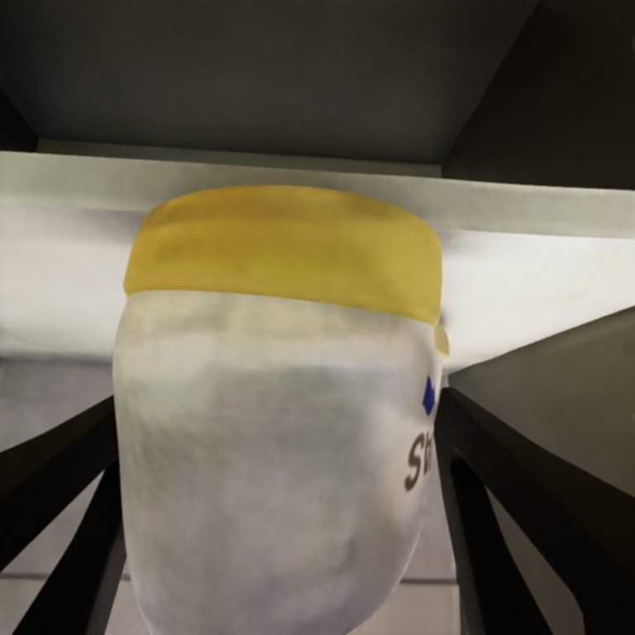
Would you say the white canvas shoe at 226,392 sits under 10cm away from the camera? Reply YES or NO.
YES

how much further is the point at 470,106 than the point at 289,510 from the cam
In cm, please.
31

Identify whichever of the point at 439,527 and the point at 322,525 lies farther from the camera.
point at 439,527

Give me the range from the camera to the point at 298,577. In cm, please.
7

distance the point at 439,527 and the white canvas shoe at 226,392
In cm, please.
37

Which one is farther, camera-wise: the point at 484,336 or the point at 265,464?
point at 484,336

